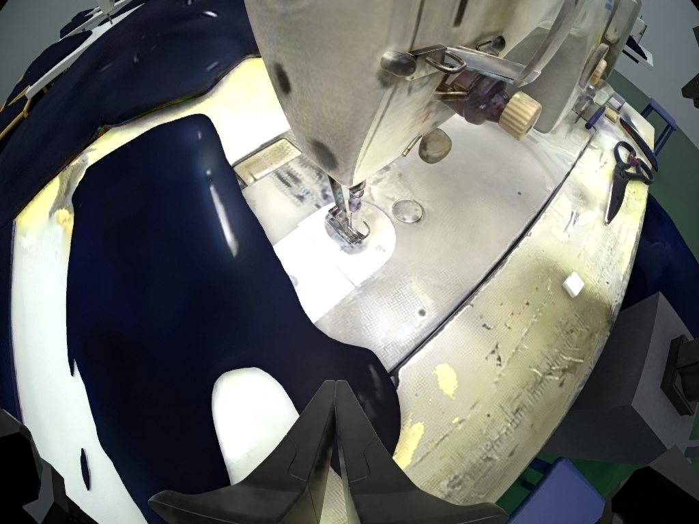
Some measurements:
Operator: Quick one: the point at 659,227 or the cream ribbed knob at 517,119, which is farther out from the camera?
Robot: The point at 659,227
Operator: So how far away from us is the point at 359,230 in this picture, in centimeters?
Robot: 21.4 cm
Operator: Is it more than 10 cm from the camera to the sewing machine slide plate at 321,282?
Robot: Yes
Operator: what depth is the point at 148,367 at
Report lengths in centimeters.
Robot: 15.7 cm
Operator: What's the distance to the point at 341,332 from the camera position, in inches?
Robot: 7.1 in
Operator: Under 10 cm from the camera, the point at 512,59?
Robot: No
